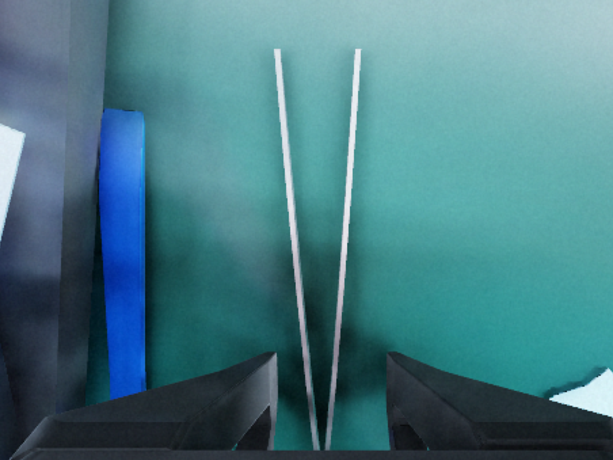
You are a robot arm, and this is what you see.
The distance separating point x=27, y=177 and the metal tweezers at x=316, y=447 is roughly 3.7 inches.
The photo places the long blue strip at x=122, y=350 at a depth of 5.5 inches.
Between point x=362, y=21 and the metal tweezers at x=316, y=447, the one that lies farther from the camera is the metal tweezers at x=316, y=447.
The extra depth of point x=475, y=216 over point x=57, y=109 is 1.0 inches.
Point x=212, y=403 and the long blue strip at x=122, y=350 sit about 2.6 inches from each other.
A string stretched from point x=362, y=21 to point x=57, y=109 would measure 2.4 inches.
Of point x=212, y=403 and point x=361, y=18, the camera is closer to point x=212, y=403.
